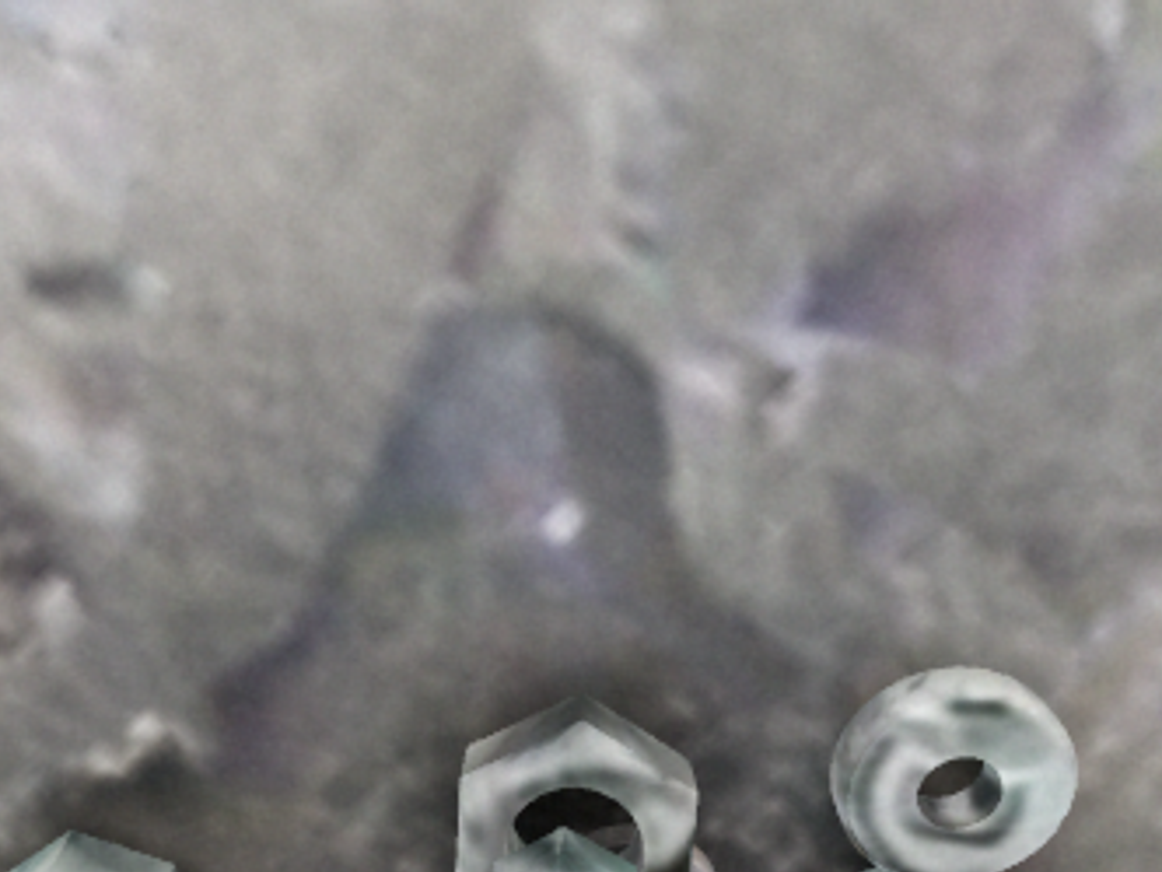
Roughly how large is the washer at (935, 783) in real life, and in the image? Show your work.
Actual size ≈ 2.3 cm
Endpoints: (844, 829), (1060, 721)
Size in the image = √((1060 − 844)² + (829 − 721)²) = 241 px
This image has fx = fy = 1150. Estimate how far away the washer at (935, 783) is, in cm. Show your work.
Distance from the camera = focal length × actual size ÷ size in the image = 1150 × 2.3 ÷ 241 = 11.0 cm
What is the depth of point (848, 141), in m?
0.094
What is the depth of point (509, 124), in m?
0.093
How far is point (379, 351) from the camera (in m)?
0.100
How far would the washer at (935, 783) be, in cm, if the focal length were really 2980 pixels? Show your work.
Distance from the camera = focal length × actual size ÷ size in the image = 2980 × 2.3 ÷ 241 = 28.4 cm
